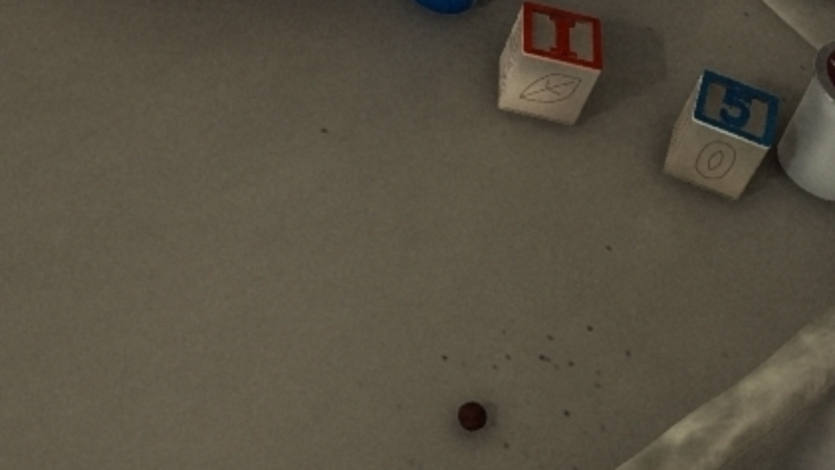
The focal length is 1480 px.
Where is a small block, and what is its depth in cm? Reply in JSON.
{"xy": [730, 117], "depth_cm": 53.0}
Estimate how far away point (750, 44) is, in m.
0.613
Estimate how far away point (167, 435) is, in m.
0.426
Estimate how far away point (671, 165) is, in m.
0.543
